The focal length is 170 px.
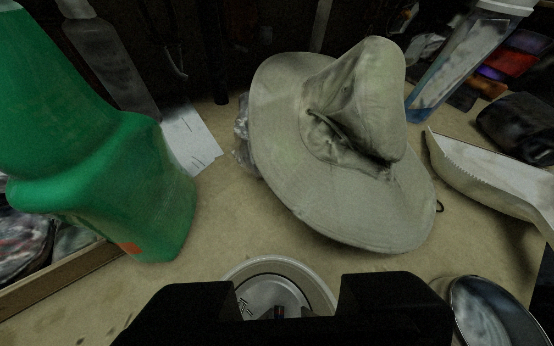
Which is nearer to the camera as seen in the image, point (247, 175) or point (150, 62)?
point (247, 175)

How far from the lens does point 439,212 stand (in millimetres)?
260

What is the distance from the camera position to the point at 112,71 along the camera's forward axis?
0.754ft

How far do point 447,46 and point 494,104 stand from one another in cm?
20.0

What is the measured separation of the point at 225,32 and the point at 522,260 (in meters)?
0.606

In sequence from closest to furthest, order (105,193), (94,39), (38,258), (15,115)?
(15,115) < (105,193) < (38,258) < (94,39)

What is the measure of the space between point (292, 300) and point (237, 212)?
0.122m

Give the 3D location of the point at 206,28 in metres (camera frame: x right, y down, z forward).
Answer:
(-0.117, -0.239, 0.272)

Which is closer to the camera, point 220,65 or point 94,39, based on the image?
point 94,39

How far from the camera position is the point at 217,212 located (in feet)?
0.752

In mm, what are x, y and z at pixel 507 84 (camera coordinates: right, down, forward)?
(728, -282, 517)

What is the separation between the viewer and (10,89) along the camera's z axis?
0.221 ft

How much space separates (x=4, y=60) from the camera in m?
0.065

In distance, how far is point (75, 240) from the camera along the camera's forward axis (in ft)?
0.543

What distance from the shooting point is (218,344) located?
0.096 feet

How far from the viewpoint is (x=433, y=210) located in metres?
0.246

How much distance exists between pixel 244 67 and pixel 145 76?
0.217 meters

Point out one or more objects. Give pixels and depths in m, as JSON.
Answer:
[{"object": "white dustpan", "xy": [502, 185], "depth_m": 0.303}, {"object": "shallow rectangular tray", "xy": [13, 303], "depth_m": 0.146}, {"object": "beige wide brim hat", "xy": [310, 128], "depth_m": 0.240}, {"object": "grey bottle", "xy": [118, 65], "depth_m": 0.230}, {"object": "green spray bottle", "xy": [137, 170], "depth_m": 0.125}]
